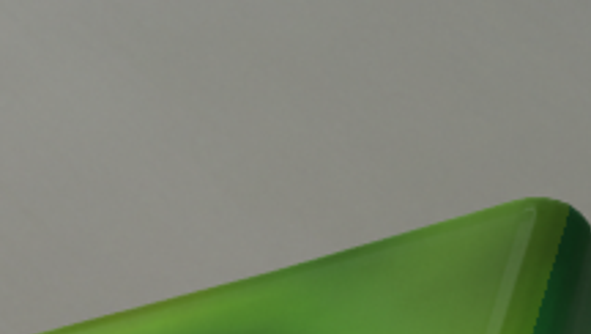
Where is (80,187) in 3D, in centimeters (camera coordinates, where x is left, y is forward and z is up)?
(3.2, 66.4, -0.3)

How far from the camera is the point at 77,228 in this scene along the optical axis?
2.141ft

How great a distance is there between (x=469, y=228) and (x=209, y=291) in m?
0.03

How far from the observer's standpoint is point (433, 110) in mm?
643

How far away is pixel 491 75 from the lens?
0.65 meters

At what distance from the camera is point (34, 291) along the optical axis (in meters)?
0.64

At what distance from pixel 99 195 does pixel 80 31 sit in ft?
0.19

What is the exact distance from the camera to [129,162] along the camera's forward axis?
2.180ft

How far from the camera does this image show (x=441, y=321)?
0.47m

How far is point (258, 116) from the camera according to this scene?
0.66 metres

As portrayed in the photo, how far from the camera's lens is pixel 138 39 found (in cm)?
70.0

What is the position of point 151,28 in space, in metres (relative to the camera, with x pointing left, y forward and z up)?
(0.022, 0.702, 0.021)

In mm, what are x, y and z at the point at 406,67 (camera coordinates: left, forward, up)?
(-16, 658, 15)

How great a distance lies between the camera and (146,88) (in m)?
0.68
